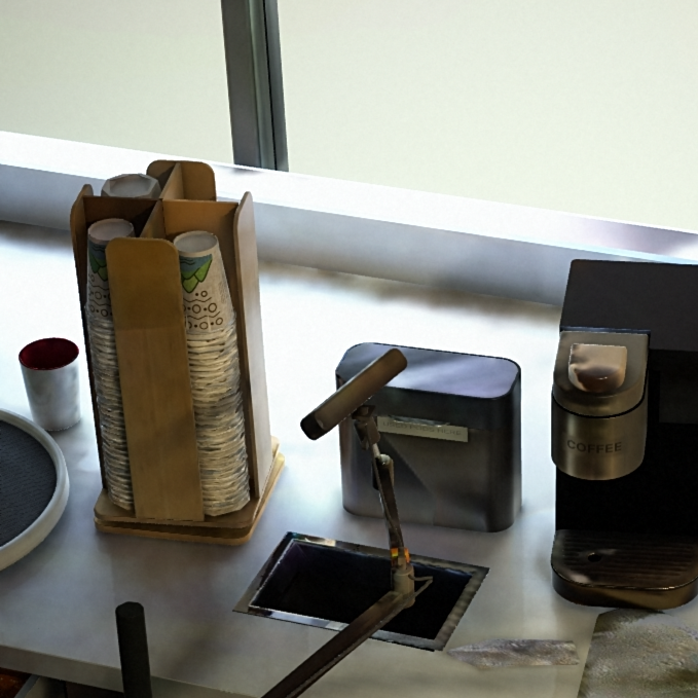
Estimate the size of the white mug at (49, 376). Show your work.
Real span ≈ 13.5 cm
Edge pixels: (48, 337), (51, 430)
Span in pixels = √((51 - 48)² + (430 - 337)²) = 93 px
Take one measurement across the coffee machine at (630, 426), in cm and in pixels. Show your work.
Real span ≈ 46.4 cm
Edge pixels: (623, 608), (638, 262)
Span in pixels = √((638 - 623)² + (608 - 262)²) = 346 px
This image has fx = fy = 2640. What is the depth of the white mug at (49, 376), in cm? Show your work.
Distance from the camera = focal length · real span / span in pixels = 2640 · 13.5 / 93 = 383.2 cm
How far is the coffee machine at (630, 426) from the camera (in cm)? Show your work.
Distance from the camera = focal length · real span / span in pixels = 2640 · 46.4 / 346 = 354.0 cm
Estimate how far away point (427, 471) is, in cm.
354.2
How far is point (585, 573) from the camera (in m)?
3.429
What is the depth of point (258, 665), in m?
3.338
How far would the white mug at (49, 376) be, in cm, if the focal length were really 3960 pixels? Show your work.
Distance from the camera = focal length · real span / span in pixels = 3960 · 13.5 / 93 = 574.8 cm
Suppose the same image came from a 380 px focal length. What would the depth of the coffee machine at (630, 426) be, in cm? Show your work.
Distance from the camera = focal length · real span / span in pixels = 380 · 46.4 / 346 = 51.0 cm
